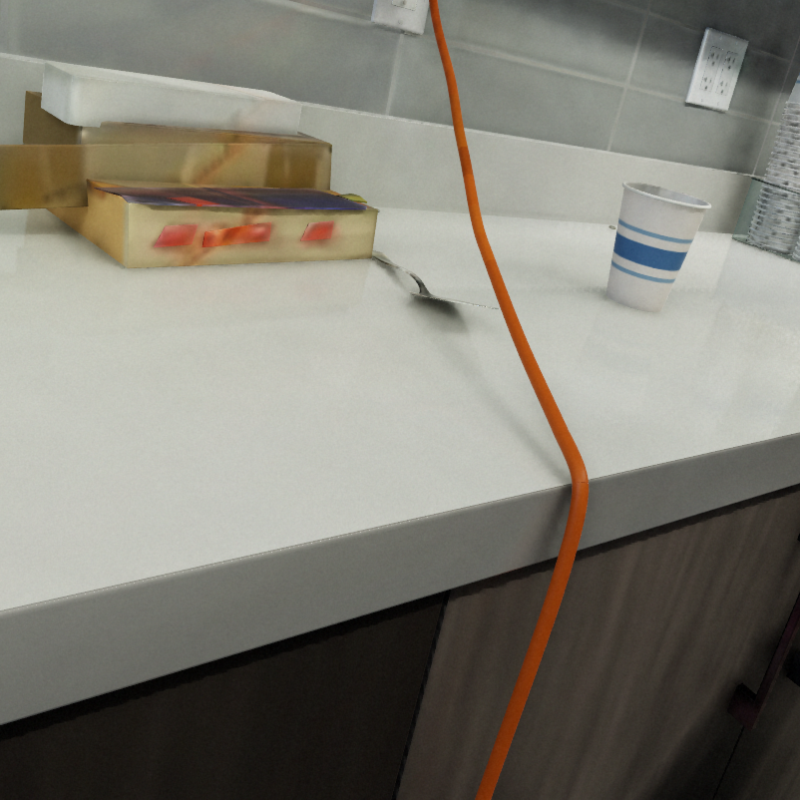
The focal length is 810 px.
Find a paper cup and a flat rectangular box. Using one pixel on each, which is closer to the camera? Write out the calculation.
Paper cup: at (648, 243), depth ~ 79.0 cm
Flat rectangular box: at (137, 222), depth ~ 58.2 cm
Comparison: 58.2 < 79.0
Closer to the camera: flat rectangular box
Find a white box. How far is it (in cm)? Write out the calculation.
Pixel: (209, 101)
Opposite edges: (42, 90), (298, 124)
Size in the image = sqrt((298 - 42)**2 + (124 - 90)**2) = 258 px
Real size ~ 22.4 cm
Distance from the camera = focal length * real size / size in the image = 810 * 22.4 / 258 = 70.3 cm
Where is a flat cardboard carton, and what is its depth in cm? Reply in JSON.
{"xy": [69, 152], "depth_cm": 60.2}
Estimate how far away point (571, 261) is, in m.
0.957
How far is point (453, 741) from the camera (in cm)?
48.3
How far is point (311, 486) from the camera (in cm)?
37.7
